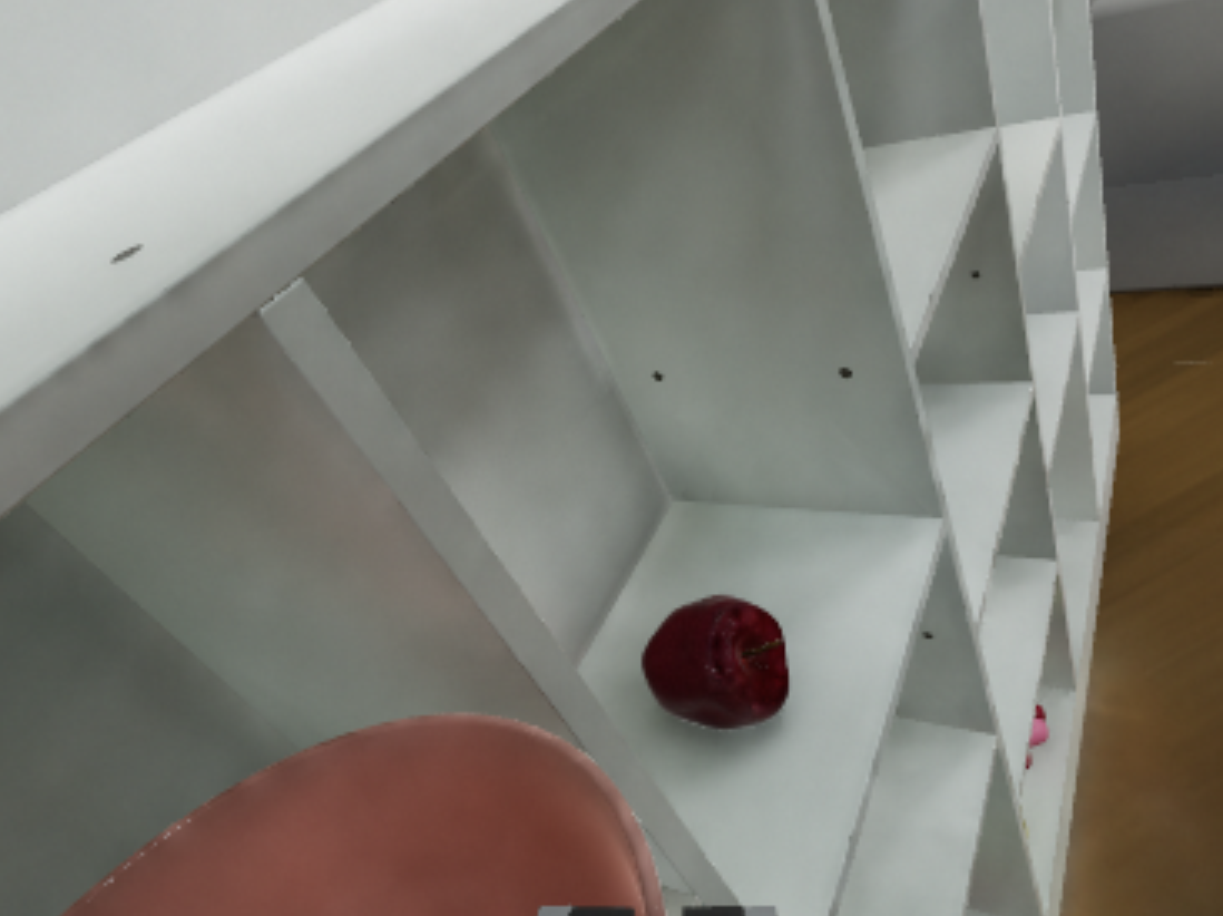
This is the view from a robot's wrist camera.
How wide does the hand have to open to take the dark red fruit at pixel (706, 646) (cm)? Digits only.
7.6

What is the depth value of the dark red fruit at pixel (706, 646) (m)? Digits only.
0.433

